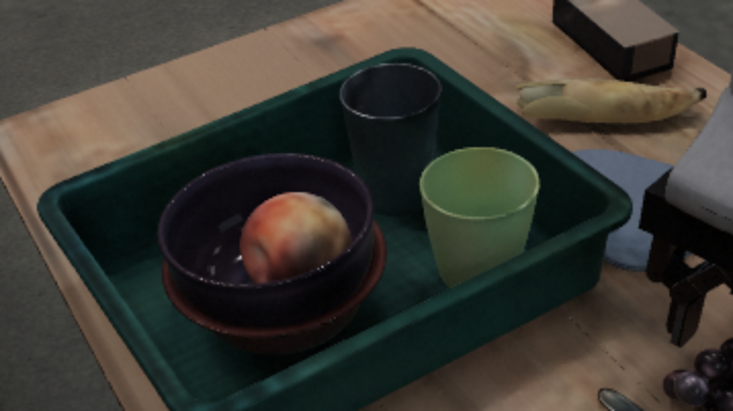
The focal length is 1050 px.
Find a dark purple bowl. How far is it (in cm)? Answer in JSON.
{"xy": [216, 197], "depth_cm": 75.3}
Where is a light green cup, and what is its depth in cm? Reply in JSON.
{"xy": [492, 219], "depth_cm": 67.6}
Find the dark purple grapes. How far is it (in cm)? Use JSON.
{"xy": [727, 371], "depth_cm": 64.3}
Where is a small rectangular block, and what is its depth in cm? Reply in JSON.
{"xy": [641, 48], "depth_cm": 89.9}
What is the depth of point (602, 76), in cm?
93.2
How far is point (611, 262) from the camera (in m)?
0.76
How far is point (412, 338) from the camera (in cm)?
65.8
